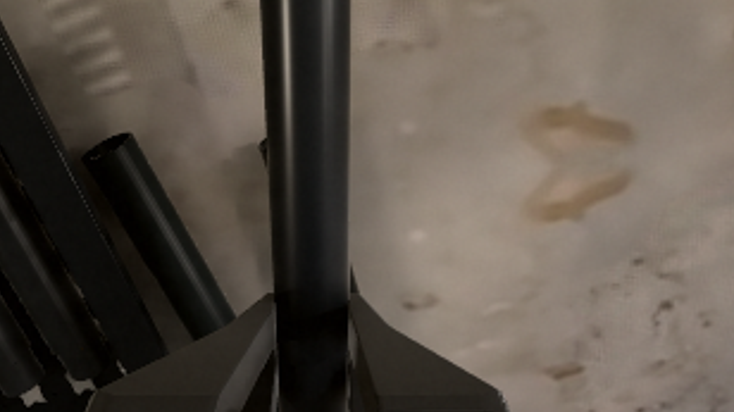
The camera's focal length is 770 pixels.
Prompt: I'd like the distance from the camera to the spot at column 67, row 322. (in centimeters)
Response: about 25.2 cm

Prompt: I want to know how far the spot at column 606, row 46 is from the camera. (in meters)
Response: about 0.235 m

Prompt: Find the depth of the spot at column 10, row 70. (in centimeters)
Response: about 19.9 cm

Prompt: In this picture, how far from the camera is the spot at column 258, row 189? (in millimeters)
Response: about 252 mm

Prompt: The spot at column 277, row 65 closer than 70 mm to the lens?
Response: nope

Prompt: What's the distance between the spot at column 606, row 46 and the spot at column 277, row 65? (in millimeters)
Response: about 127 mm

